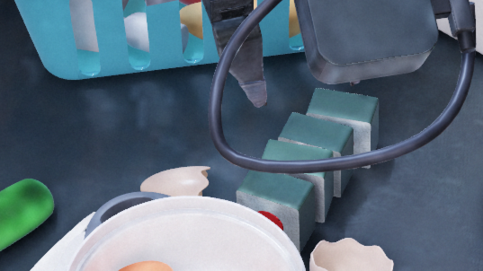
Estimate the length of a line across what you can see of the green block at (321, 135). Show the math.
Physical size ~ 3.9 cm
Edge pixels: (284, 126), (353, 144)
Size in pixels = sqrt((353 - 284)**2 + (144 - 126)**2) = 71 px
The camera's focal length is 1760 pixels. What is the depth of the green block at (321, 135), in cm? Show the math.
Depth = focal length * physical size / size in pixels = 1760 * 3.9 / 71 = 96.7 cm
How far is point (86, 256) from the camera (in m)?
0.851
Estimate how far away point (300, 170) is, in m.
0.644
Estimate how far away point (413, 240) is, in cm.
95.6
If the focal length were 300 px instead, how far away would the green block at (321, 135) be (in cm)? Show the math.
Depth = focal length * physical size / size in pixels = 300 * 3.9 / 71 = 16.5 cm
